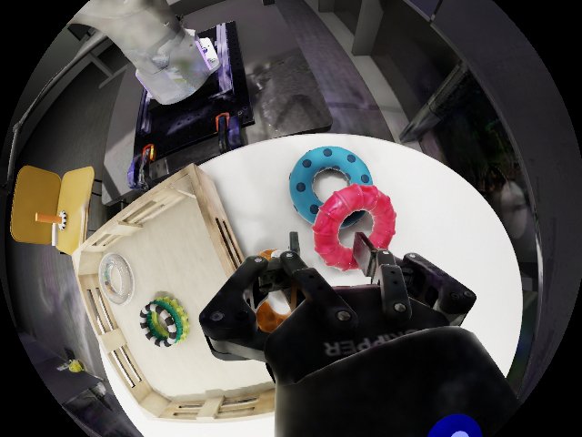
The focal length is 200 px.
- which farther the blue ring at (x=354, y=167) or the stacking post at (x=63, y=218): The stacking post
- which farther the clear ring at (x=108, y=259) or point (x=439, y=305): The clear ring at (x=108, y=259)
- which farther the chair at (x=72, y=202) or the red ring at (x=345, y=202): The chair
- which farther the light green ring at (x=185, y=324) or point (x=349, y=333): The light green ring at (x=185, y=324)
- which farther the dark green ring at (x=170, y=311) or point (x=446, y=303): The dark green ring at (x=170, y=311)
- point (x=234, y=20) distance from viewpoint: 412 millimeters
